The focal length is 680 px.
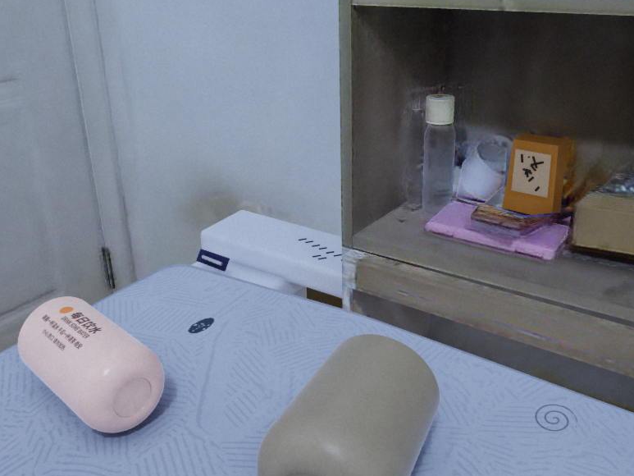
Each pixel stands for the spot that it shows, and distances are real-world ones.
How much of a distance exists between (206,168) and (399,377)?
127.0 cm

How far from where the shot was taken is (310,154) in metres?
1.40

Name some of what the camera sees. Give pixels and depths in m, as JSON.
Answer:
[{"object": "taupe cylindrical container", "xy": [372, 448], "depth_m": 0.336}, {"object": "white rectangular box", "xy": [285, 253], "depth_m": 1.111}, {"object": "orange box", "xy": [537, 194], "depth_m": 0.942}, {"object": "pink bottle", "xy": [69, 359], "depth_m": 0.435}]

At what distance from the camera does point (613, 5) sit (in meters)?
0.65

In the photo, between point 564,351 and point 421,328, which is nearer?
point 564,351

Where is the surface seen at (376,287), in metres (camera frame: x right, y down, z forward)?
(0.078, 0.066, 0.904)

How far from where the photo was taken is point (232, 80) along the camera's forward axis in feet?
4.76

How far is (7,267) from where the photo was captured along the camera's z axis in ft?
4.91

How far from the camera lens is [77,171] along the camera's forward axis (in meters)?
1.59

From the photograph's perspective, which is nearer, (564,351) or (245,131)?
(564,351)

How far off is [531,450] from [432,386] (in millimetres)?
83

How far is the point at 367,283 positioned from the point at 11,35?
95.6cm

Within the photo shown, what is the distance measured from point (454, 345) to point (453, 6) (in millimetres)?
664

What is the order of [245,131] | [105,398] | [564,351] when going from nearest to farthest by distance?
[105,398], [564,351], [245,131]

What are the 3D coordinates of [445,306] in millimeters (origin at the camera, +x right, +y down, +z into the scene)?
(159, 85, 847)

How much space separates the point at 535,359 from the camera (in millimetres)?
1139

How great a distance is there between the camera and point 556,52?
94.7 cm

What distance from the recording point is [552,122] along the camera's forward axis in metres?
0.98
